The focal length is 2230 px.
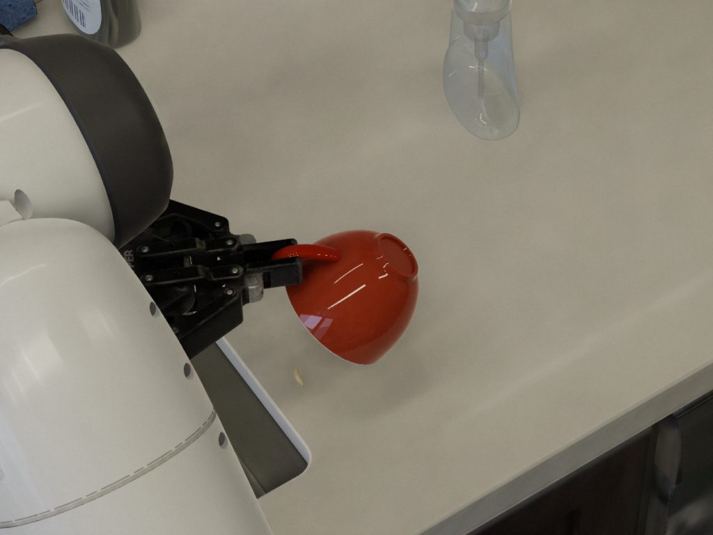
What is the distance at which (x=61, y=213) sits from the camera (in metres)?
0.99

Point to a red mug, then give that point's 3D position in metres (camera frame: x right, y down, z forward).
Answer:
(353, 270), at (-0.002, 0.002, 1.498)

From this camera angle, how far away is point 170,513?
0.92 meters

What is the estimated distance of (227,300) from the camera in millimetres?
1464

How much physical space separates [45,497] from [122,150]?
0.17m

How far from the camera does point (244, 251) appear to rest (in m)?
1.50

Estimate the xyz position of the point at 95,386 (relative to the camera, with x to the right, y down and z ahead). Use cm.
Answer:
(-10.6, 4.8, 91.0)

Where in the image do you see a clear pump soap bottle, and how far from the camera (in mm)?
(494, 86), 1679 mm

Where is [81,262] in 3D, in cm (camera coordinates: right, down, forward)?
(-11.3, -0.2, 92.1)

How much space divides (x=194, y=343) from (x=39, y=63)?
0.47 m

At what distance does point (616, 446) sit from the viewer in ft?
5.26

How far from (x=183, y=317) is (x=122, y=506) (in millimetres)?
546

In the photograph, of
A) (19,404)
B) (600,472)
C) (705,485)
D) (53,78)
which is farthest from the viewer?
(705,485)

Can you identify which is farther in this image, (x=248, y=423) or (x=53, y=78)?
(x=248, y=423)

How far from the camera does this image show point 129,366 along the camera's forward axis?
0.92 m

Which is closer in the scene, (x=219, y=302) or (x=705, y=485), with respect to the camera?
(x=219, y=302)

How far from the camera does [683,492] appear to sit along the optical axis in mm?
1709

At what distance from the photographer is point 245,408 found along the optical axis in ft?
5.45
